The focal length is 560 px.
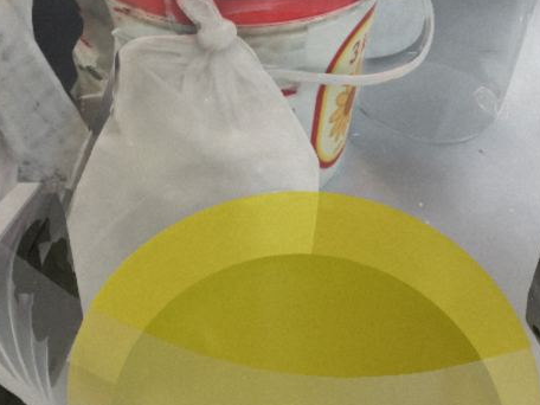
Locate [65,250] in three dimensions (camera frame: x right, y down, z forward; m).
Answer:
(-0.030, 0.007, 0.082)

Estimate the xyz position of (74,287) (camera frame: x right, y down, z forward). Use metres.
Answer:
(-0.030, 0.013, 0.086)

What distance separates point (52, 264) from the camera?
3.06 inches

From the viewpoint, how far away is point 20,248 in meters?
0.068

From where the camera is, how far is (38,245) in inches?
2.85

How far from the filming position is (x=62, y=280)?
0.266 ft

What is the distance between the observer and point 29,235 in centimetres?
7.1

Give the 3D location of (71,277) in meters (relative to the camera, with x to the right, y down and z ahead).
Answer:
(-0.030, 0.011, 0.084)

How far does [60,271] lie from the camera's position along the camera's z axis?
0.080 meters

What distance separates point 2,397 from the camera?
6.3 cm

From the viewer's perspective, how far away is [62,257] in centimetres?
8.1

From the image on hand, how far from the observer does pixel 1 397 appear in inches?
2.47
